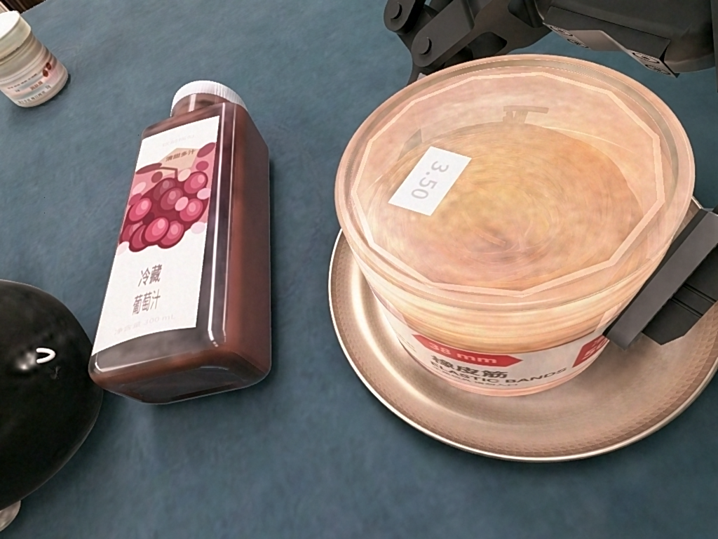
Question: Calculate the distance from the surface at <486, 24> to the small white jar at <43, 75>.
Answer: 365 millimetres.

Question: Estimate how far the surface at <19, 330> lies from the surface at <227, 228> in the physical scene.
Answer: 78 millimetres.

Question: The surface at <486, 24> or the small white jar at <43, 75>, farther from camera?
Answer: The small white jar at <43, 75>.

Question: How far from the camera would you say the surface at <227, 228> is?
Answer: 169 millimetres.

Question: Can you see whether the surface at <601, 354> or the surface at <95, 387> is farther from the camera?
Answer: The surface at <95, 387>.

Question: distance camera the surface at <242, 238>
Answer: 172 millimetres.

Question: please estimate depth for the surface at <517, 421>
Answer: 141 millimetres.

Question: Tell me how far into the scene the surface at <19, 330> sits, measured from the camera.
Answer: 147 millimetres.

